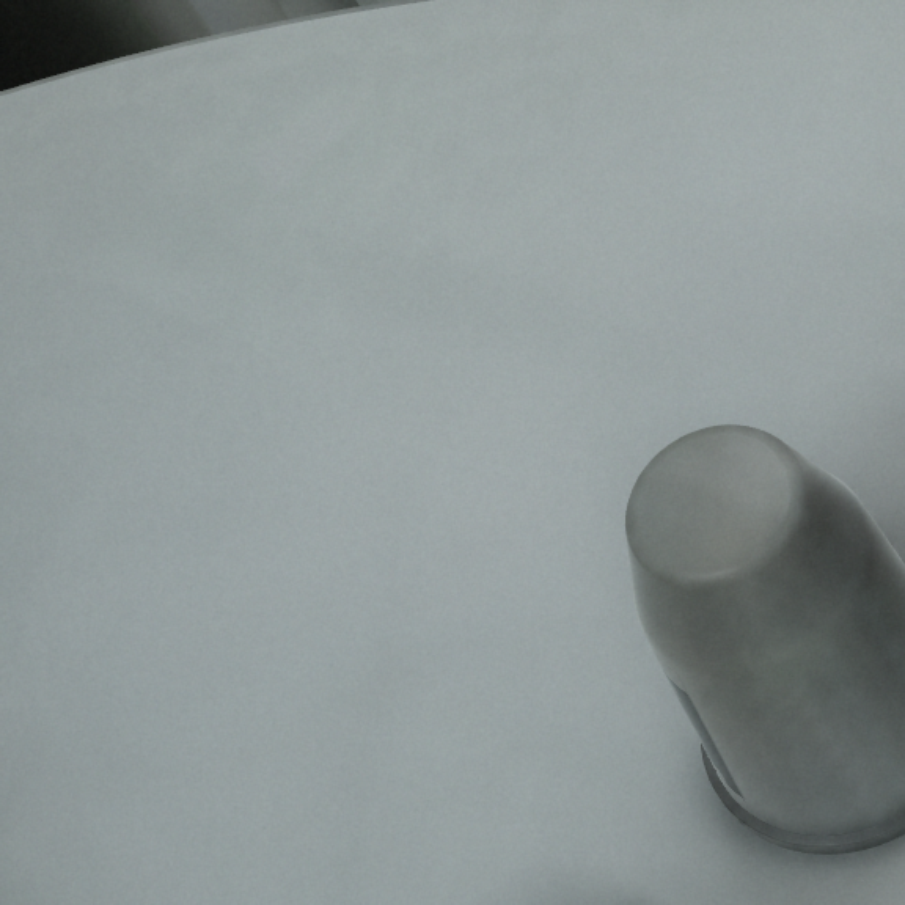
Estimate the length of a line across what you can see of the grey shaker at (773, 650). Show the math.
Actual size ~ 4.1 cm
Edge pixels: (688, 718), (896, 554)
Size in pixels = sqrt((896 - 688)**2 + (718 - 554)**2) = 265 px
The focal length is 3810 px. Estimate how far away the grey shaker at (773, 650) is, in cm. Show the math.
Distance from the camera = focal length * actual size / size in pixels = 3810 * 4.1 / 265 = 58.9 cm
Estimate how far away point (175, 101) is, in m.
0.727
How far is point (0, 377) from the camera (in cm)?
70.5
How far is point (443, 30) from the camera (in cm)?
71.4
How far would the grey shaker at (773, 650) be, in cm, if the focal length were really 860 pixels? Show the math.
Distance from the camera = focal length * actual size / size in pixels = 860 * 4.1 / 265 = 13.3 cm
